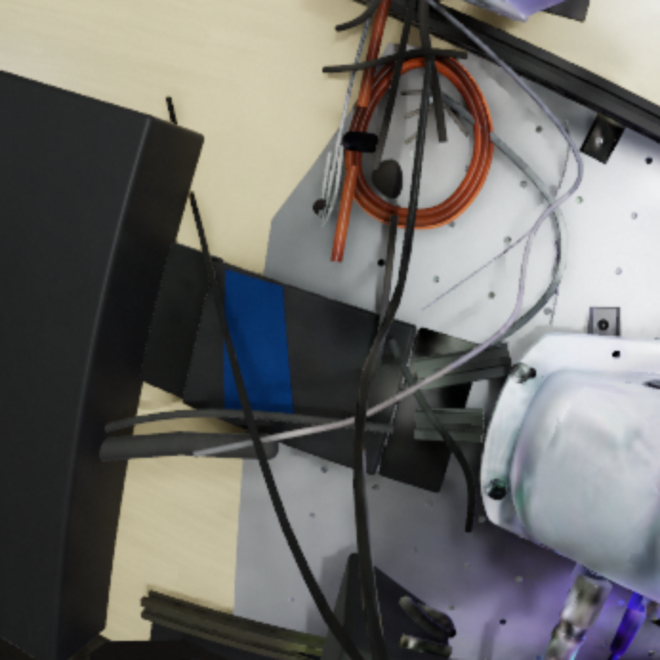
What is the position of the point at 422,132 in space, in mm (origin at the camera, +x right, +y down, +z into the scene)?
(50, -109, 373)

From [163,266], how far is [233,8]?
0.209 m

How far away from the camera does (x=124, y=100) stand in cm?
54.7

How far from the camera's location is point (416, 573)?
0.511m

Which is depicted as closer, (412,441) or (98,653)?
(412,441)

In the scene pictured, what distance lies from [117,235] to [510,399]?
0.281m

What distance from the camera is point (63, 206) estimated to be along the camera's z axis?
18.56 inches

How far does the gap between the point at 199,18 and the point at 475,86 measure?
0.780 feet

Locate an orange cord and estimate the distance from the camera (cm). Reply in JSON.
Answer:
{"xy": [374, 86], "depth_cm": 46.3}

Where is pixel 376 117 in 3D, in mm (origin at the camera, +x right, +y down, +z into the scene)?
(31, -150, 479)

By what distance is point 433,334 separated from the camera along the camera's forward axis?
479 millimetres

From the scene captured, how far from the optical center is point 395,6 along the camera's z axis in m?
0.446

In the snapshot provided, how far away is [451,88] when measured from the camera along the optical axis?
463 millimetres

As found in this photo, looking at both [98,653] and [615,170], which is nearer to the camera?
[615,170]

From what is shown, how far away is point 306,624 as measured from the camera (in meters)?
0.543

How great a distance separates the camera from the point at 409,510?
50.7 cm

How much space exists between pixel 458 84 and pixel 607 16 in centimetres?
12.4

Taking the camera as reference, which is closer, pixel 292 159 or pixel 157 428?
pixel 292 159
